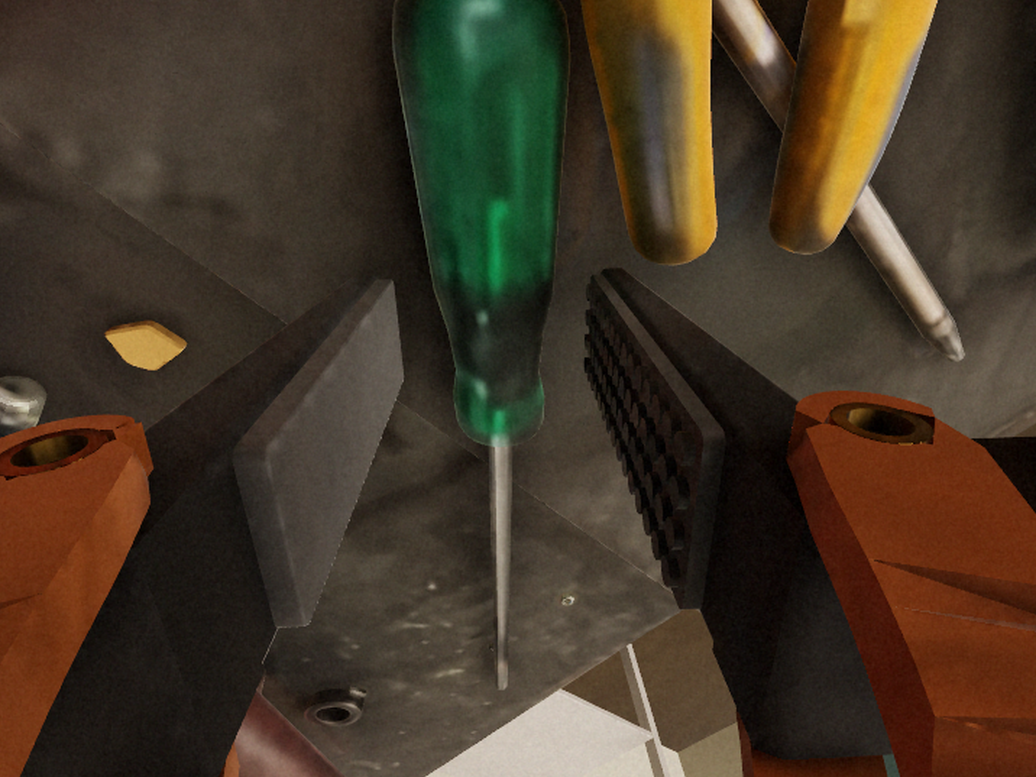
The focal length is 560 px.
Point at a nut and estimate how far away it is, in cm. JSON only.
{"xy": [347, 702], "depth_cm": 21.3}
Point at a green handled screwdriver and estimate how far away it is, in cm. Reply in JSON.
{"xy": [481, 246], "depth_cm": 9.9}
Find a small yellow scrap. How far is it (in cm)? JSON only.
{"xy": [135, 346], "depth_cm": 12.7}
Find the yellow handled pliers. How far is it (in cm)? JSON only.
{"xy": [672, 161], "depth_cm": 8.2}
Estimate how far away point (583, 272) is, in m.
0.126
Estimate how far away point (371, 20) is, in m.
0.096
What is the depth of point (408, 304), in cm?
12.6
